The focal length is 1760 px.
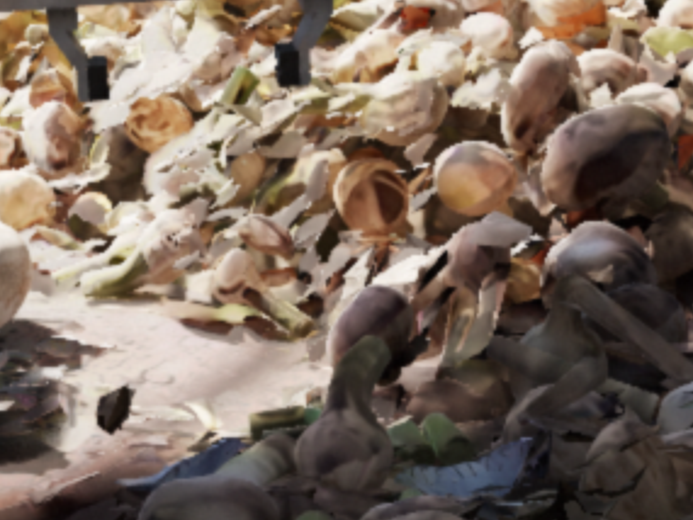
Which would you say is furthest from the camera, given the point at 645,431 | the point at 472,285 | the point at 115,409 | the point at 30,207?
the point at 30,207

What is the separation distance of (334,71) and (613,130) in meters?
0.18

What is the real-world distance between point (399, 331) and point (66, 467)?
18.3 cm

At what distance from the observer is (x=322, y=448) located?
79.0cm

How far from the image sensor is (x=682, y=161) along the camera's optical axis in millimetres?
1079

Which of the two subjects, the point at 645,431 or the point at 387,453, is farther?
the point at 387,453

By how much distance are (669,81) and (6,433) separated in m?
0.47

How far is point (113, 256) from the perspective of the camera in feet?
3.46

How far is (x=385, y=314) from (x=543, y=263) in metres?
0.14

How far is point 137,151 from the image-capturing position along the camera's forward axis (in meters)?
1.14

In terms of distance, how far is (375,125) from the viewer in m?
1.02

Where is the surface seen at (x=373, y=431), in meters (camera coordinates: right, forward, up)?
(0.012, 0.795, -0.077)

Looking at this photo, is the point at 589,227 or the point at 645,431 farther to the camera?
the point at 589,227

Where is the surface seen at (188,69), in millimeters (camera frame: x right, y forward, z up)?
(-96, 1065, 116)

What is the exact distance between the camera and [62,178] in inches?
44.01

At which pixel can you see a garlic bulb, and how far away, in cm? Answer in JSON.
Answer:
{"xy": [570, 326], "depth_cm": 86.6}

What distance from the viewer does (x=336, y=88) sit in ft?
3.35

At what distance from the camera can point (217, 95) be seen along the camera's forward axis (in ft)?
3.47
